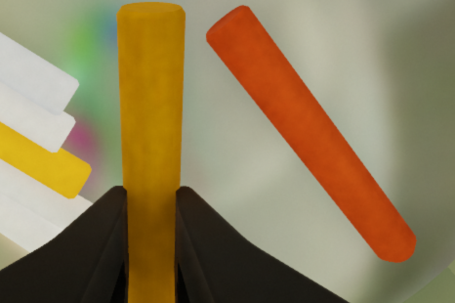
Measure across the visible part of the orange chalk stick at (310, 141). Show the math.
Physical size: about 1.0 cm
Endpoints: (296, 152), (333, 124)
Size in pixels = sqrt((333 - 296)^2 + (152 - 124)^2) = 46 px
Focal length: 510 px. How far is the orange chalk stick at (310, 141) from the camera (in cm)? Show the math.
Depth = focal length * physical size / size in pixels = 510 * 1.0 / 46 = 11.1 cm
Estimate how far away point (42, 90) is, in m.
0.109
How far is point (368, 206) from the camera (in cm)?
11.4
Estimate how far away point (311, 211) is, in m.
0.126
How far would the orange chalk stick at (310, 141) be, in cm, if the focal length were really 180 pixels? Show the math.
Depth = focal length * physical size / size in pixels = 180 * 1.0 / 46 = 3.9 cm
